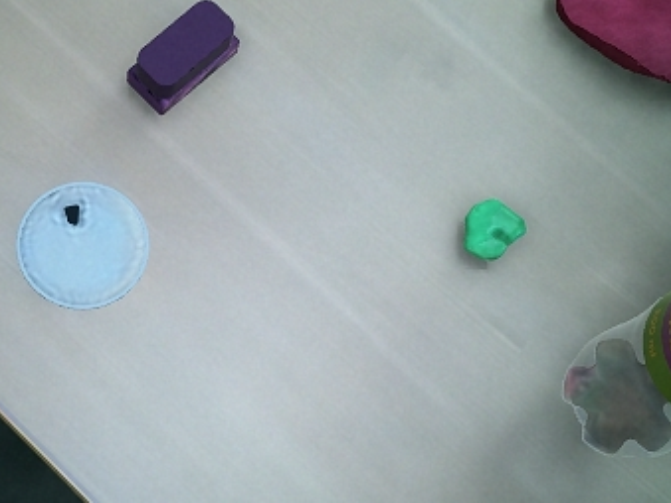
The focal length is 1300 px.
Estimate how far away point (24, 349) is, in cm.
72.8
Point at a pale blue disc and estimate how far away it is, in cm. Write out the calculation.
Location: (84, 244)
Endpoints: (20, 245), (143, 245)
Apparent size = 143 - 20 = 123 px
Actual size ≈ 7.1 cm
Depth = focal length × actual size / apparent size = 1300 × 7.1 / 123 = 75.0 cm
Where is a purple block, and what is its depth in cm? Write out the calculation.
Location: (189, 48)
Endpoints: (138, 93), (229, 16)
Apparent size = √((229 - 138)² + (93 - 16)²) = 119 px
Actual size ≈ 7.0 cm
Depth = focal length × actual size / apparent size = 1300 × 7.0 / 119 = 76.5 cm
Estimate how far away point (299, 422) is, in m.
0.725
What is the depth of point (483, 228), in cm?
74.6
